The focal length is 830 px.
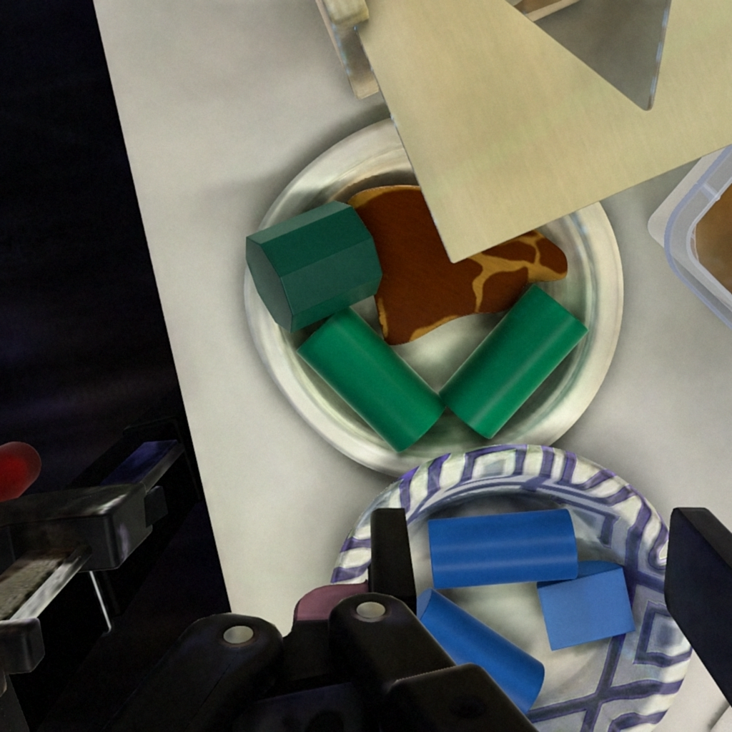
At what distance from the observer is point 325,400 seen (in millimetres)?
355

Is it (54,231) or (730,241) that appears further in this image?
(54,231)

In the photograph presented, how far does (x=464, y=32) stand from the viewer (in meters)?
0.215

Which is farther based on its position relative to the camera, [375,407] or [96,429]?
[96,429]

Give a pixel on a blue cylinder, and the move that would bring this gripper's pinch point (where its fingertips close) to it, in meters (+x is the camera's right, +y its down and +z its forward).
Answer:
(467, 552), offset (0.009, 0.041, 0.177)

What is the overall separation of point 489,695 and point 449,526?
26.3 cm

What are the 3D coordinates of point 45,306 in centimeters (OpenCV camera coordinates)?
(-43.3, -8.1, 112.7)

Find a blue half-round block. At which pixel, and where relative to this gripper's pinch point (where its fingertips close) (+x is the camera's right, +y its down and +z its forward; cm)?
[588,615], offset (6.1, 7.0, 18.8)

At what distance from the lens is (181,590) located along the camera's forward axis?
119.4cm

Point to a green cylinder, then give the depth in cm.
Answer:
(363, 354), 33.3 cm

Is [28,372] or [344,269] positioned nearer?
[344,269]

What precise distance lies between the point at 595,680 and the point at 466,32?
282 millimetres

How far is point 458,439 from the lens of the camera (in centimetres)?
35.7

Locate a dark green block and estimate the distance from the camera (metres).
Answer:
[332, 275], 0.313 metres

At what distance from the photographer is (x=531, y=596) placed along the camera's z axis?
0.378 metres

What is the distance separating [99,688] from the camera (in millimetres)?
1226

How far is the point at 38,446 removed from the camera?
116.2 centimetres

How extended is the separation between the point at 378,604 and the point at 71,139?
1.091 m

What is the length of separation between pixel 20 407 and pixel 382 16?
1.064 m

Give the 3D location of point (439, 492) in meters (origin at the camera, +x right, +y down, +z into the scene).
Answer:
(0.031, 0.052, 0.345)

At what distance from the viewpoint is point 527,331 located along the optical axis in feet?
1.078
